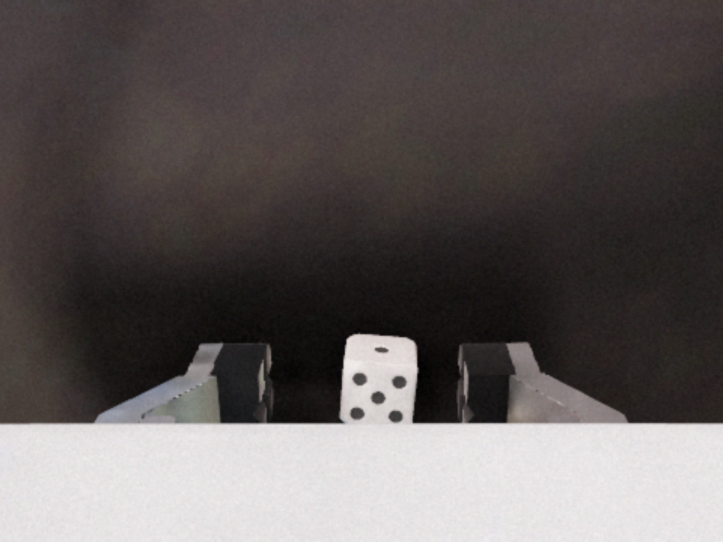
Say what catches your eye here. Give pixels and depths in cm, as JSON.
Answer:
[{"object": "white die", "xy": [368, 378], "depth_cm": 16.7}]

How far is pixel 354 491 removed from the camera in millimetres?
105

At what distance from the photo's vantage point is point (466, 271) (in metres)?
0.175

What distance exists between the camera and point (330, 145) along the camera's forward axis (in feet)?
0.546

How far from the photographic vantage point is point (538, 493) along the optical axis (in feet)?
0.342

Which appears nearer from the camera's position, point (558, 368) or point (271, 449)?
point (271, 449)

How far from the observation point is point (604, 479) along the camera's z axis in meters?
0.107

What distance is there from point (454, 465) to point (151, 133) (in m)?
0.098

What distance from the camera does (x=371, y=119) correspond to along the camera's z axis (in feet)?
0.538

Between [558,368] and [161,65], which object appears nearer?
[161,65]

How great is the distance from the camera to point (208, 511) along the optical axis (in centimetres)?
10.2

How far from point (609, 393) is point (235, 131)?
0.104m

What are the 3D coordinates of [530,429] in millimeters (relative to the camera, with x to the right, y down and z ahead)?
(26, 24, 119)

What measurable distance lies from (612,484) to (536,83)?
0.086m

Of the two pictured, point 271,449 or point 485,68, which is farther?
point 485,68

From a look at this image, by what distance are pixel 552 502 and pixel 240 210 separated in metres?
0.097

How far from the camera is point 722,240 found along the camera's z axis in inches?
6.69

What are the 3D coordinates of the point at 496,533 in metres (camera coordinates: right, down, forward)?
(0.017, 0.032, 0.097)
